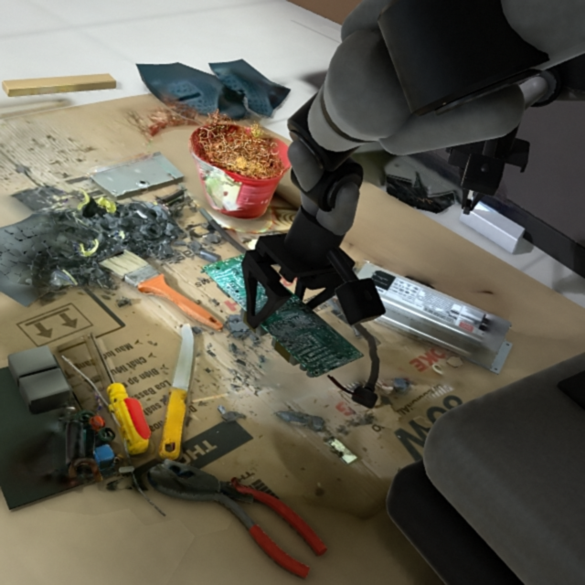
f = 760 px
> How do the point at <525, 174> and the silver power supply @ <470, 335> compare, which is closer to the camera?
The silver power supply @ <470, 335>
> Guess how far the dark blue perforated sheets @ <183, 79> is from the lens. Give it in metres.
1.50 metres
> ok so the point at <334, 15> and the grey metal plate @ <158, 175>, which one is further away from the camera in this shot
The point at <334, 15>
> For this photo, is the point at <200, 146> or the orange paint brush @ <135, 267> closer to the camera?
The orange paint brush @ <135, 267>
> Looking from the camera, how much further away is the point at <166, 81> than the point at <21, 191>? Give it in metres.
0.32 metres
